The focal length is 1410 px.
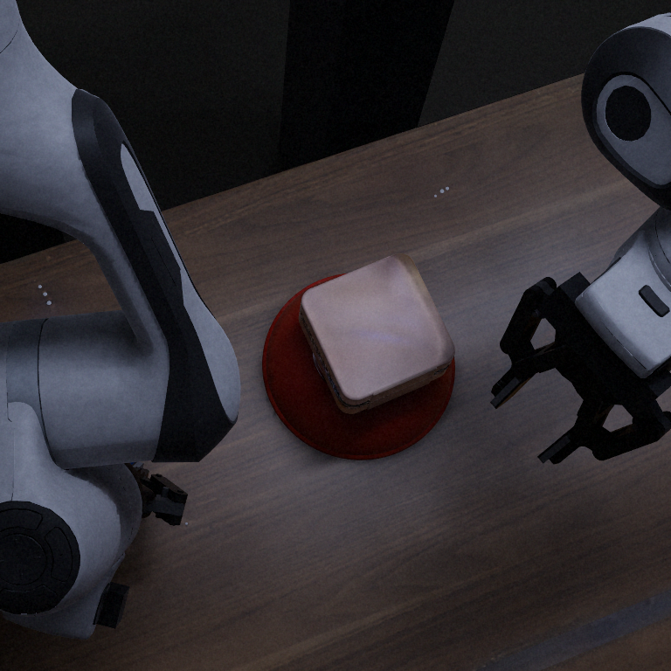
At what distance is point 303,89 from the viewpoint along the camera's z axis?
186.0cm

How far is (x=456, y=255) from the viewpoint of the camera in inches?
48.82

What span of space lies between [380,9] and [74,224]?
0.87 m

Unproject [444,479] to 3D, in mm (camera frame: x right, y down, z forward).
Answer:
(91, 121, 1183)

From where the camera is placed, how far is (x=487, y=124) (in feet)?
4.19

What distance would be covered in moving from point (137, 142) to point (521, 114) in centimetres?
102.4

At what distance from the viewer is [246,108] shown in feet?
7.26

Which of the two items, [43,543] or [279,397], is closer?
[43,543]

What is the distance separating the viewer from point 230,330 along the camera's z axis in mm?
1206

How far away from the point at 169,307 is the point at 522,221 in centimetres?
52.9

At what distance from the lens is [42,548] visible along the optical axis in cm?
81.5

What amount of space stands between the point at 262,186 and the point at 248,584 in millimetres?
349

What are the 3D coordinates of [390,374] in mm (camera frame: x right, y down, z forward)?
(43, 30, 1096)

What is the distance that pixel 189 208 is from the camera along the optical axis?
123.5cm

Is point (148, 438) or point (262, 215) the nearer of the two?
point (148, 438)

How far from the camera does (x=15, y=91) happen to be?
2.301 ft

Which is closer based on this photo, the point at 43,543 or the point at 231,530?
the point at 43,543
